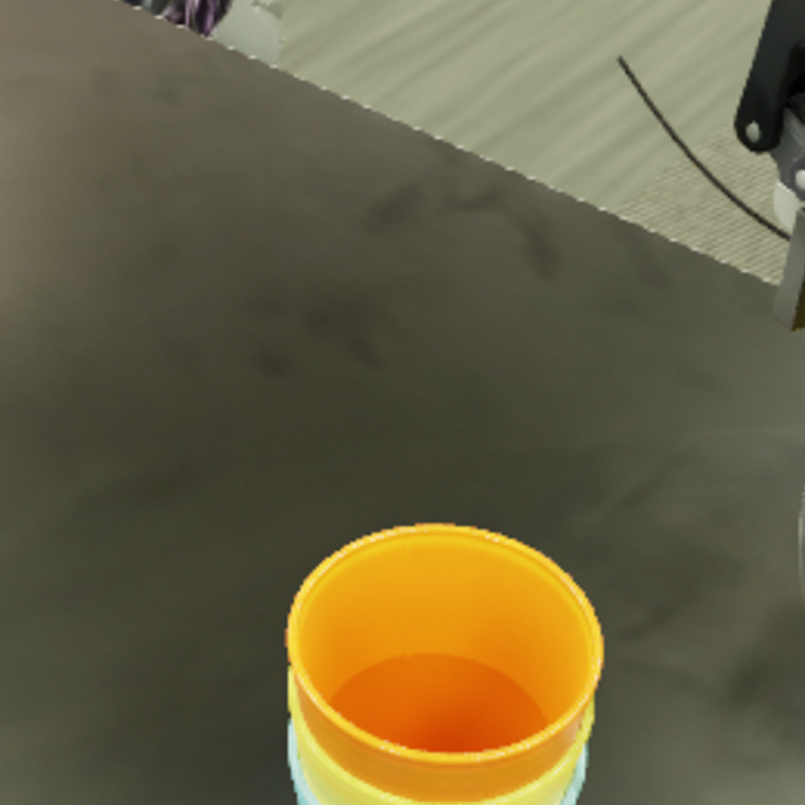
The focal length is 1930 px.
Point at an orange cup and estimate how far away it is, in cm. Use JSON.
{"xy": [484, 688], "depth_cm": 53.0}
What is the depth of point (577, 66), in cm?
231.1
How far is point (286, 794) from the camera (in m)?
0.593
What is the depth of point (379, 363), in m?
0.747
